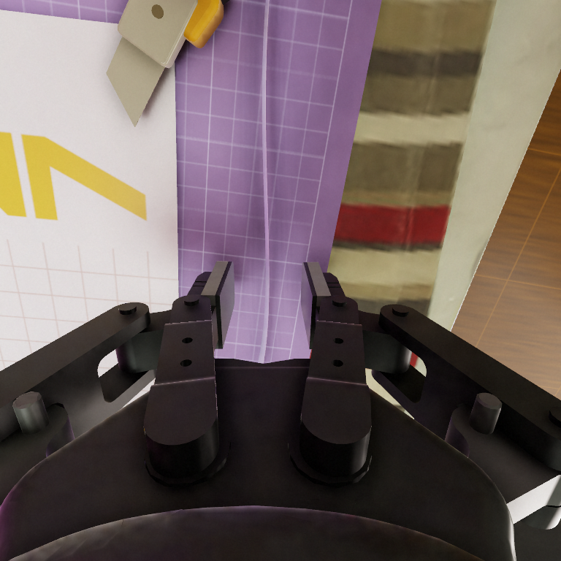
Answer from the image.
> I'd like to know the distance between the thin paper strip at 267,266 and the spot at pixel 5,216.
That's roughly 12.0 cm.
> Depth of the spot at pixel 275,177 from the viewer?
15.5 cm, roughly.
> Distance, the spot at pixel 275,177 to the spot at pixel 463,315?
The distance is about 144.5 cm.
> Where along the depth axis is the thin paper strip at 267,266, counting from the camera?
Maybe 16.1 cm.
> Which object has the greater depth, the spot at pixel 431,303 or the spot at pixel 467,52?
The more distant is the spot at pixel 431,303.
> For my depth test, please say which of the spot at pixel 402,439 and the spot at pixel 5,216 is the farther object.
I'd go with the spot at pixel 5,216.
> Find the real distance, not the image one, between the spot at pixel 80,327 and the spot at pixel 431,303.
Roughly 16.1 cm.
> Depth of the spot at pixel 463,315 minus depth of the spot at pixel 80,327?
Around 129.3 cm deeper.
